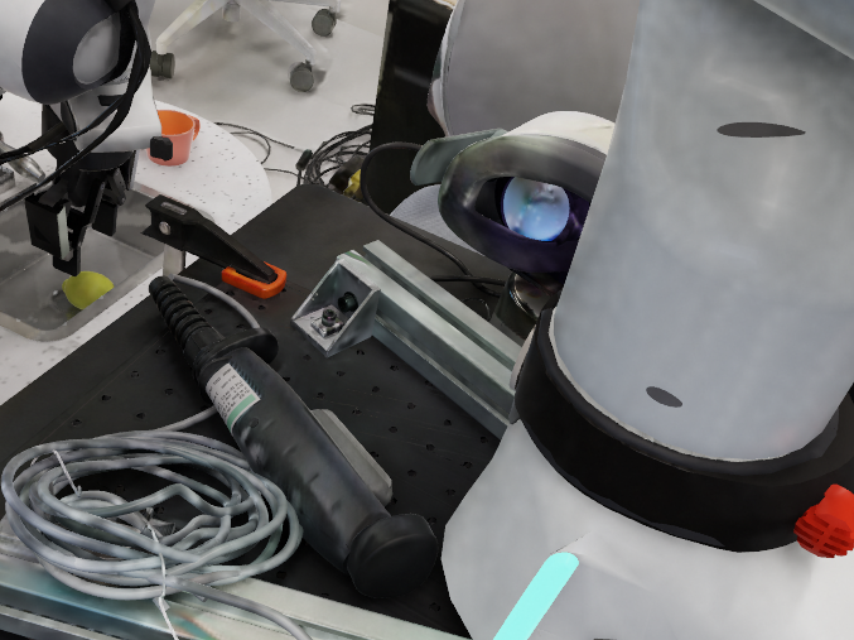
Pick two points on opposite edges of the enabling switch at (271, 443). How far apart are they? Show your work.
Physical span ≈ 4.6 cm
Edge pixels: (248, 463), (313, 410)
Span in the image = √((313 − 248)² + (463 − 410)²) = 84 px
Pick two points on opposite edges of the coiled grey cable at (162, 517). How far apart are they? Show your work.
Physical span ≈ 12.2 cm
Edge pixels: (18, 538), (287, 500)
Span in the image = √((287 − 18)² + (538 − 500)²) = 272 px
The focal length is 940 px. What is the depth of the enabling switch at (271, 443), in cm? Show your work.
Depth = focal length × physical span / span in the image = 940 × 4.6 / 84 = 51.5 cm
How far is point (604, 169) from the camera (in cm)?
31.9
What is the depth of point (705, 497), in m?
0.328
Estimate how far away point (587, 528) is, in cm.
35.6
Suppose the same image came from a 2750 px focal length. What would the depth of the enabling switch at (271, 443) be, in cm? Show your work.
Depth = focal length × physical span / span in the image = 2750 × 4.6 / 84 = 150.6 cm
